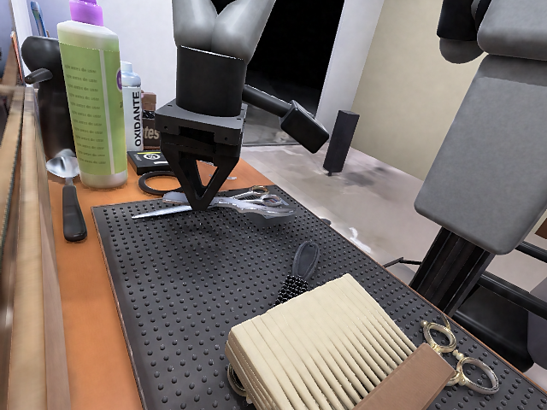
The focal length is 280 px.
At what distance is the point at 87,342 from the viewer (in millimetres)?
188

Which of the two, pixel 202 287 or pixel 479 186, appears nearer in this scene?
pixel 202 287

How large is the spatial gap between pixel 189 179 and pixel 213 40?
12.0cm

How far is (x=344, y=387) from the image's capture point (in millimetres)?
146

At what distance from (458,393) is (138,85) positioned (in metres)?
0.50

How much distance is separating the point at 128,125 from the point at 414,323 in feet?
1.47

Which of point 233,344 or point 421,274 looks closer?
point 233,344

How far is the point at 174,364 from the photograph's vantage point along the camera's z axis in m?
0.18

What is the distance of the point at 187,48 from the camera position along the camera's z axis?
0.690 ft

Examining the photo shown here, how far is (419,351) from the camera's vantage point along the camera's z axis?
16.8cm

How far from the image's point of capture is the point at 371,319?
18.4cm

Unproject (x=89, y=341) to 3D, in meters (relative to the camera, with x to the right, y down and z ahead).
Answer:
(-0.123, 0.091, 0.189)

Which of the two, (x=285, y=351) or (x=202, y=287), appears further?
(x=202, y=287)

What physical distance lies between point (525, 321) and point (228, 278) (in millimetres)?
1265

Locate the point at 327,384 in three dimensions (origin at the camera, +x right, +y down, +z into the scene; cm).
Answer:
(2.8, 9.2, 14.4)

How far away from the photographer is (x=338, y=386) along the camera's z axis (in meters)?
0.14

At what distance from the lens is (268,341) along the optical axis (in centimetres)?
15.5
